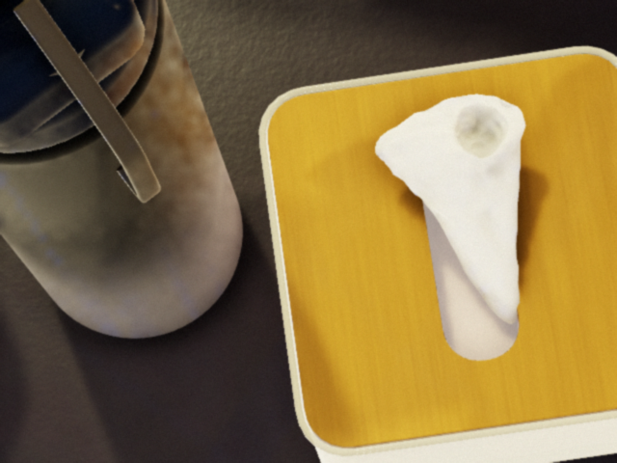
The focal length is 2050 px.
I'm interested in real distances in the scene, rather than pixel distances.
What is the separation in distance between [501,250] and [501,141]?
3.3 centimetres

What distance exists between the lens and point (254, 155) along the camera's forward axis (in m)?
0.724

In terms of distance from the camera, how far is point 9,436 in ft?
2.301

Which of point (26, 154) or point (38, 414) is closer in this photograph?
point (26, 154)

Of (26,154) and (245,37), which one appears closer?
(26,154)

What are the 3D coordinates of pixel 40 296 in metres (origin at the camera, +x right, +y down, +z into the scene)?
(-0.094, 0.023, 0.715)

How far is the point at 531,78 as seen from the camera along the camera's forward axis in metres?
0.635

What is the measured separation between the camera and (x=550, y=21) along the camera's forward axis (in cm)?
73.2

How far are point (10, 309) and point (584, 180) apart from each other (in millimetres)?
212

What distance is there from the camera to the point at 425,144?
1.997ft

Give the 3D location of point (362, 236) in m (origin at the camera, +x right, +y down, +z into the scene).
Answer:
(0.017, 0.002, 0.624)

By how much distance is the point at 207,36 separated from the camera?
2.423 ft

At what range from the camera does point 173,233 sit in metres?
0.611

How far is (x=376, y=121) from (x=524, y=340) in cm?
8.2

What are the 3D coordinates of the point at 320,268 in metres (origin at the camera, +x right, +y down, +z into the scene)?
(0.004, 0.011, 0.622)

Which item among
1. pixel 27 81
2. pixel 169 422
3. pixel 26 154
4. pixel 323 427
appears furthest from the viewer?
pixel 169 422

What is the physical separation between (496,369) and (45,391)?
0.573 ft

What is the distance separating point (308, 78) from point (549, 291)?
154 mm

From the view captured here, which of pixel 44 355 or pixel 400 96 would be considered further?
pixel 44 355

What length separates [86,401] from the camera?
0.703 meters

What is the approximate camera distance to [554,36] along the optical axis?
73.0 centimetres

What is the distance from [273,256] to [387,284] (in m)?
0.101

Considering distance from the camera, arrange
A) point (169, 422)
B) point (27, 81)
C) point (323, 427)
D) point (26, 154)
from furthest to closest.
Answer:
point (169, 422)
point (323, 427)
point (26, 154)
point (27, 81)
